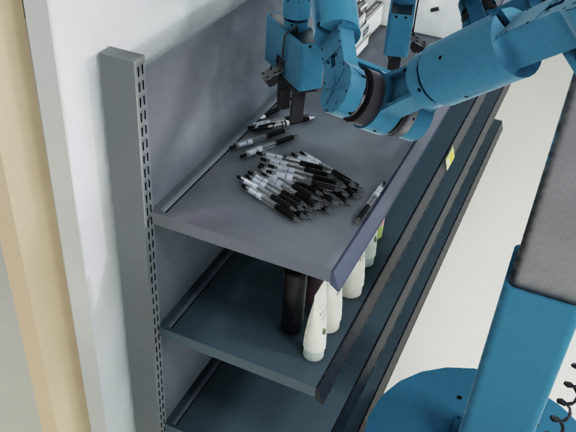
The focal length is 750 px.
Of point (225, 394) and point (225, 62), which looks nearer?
point (225, 62)

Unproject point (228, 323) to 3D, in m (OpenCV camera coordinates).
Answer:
(-0.113, 0.207, 1.436)

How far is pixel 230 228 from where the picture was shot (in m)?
1.230

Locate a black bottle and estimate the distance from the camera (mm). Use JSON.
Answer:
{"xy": [290, 288], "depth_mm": 1348}

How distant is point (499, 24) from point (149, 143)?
0.587 metres

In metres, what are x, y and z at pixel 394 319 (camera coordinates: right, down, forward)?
(0.272, 0.265, 1.925)

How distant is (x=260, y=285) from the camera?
1529 mm

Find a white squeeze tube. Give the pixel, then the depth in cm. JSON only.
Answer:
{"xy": [313, 348], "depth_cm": 134.9}

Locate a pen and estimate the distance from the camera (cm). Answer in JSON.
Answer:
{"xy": [324, 184], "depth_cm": 128.2}

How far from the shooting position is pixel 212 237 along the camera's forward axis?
123.0 cm

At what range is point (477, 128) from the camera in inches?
106.53

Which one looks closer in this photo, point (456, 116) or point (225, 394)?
point (225, 394)

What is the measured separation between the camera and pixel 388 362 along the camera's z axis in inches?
85.63

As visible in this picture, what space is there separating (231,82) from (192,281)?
0.407m

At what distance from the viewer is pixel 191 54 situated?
4.056 ft

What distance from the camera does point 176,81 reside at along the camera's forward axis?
3.989 feet

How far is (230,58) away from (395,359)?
117.9 centimetres

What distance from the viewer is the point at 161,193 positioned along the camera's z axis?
4.198ft

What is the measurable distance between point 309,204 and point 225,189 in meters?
0.159

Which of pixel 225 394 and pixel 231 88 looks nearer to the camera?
pixel 231 88
